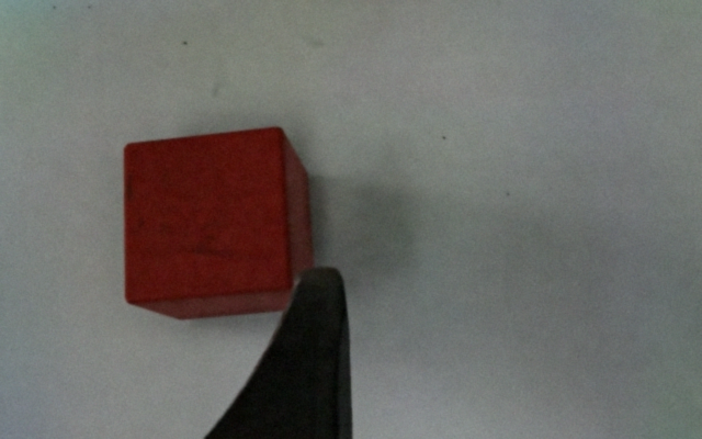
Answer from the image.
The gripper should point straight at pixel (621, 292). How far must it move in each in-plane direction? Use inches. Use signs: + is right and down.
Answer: [+2.2, +3.1]
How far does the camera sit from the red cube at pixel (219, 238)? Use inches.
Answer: 9.1
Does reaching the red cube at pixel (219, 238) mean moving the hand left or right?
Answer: left
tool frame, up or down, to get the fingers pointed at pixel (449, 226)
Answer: down
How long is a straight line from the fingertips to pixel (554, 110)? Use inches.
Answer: 6.5
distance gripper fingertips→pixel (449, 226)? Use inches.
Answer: 5.9
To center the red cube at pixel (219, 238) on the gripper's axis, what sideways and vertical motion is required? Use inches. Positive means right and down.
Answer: [-2.9, +1.9]
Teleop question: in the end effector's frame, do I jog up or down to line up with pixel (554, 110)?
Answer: down
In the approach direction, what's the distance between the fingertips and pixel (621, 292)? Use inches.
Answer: 4.3
